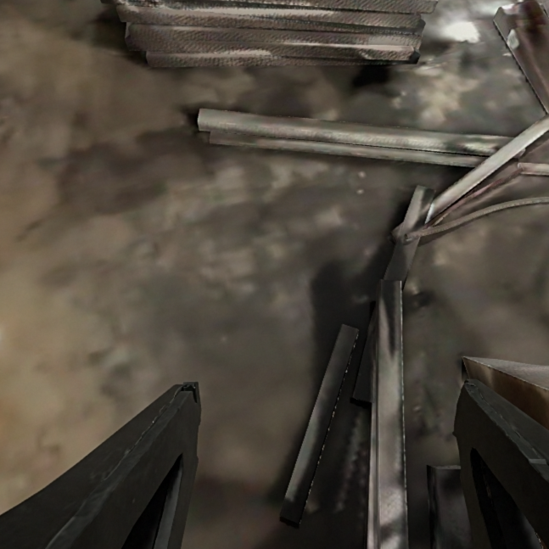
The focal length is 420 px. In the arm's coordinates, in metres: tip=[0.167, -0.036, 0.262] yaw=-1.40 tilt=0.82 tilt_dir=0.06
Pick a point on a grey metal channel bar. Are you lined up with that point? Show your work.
Grey metal channel bar: at (363, 130)
Where the gripper would land if lowered vertically: (280, 402)
Offset right in the image ≈ 0.072 m
Offset up in the image ≈ 0.254 m
Image right, in the arm's axes = (cos(yaw), sin(yaw)) = (cos(-1.40), sin(-1.40)) = (0.170, -0.985)
Image up, in the arm's axes = (-sin(yaw), cos(yaw)) = (0.985, 0.170)
Move = offset right · image right + offset up · image up = 0.072 · (0.170, -0.985) + 0.254 · (0.985, 0.170) = (0.262, -0.028) m
New position = tip + move = (0.167, -0.036) + (0.262, -0.028) = (0.429, -0.064) m
Distance to move = √(0.262² + (-0.028)²) = 0.263 m
Lined up (within 0.02 m)? 0.263 ≥ 0.02, so no
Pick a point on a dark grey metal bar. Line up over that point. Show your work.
Dark grey metal bar: at (416, 220)
Where the gripper would land if lowered vertically: (280, 402)
Offset right in the image ≈ 0.120 m
Offset up in the image ≈ 0.159 m
Image right, in the arm's axes = (cos(yaw), sin(yaw)) = (cos(-1.40), sin(-1.40)) = (0.170, -0.985)
Image up, in the arm's axes = (-sin(yaw), cos(yaw)) = (0.985, 0.170)
Move = offset right · image right + offset up · image up = 0.120 · (0.170, -0.985) + 0.159 · (0.985, 0.170) = (0.177, -0.091) m
New position = tip + move = (0.167, -0.036) + (0.177, -0.091) = (0.344, -0.127) m
Distance to move = √(0.177² + (-0.091)²) = 0.199 m
Lined up already (within 0.02 m)? 0.199 ≥ 0.02, so no
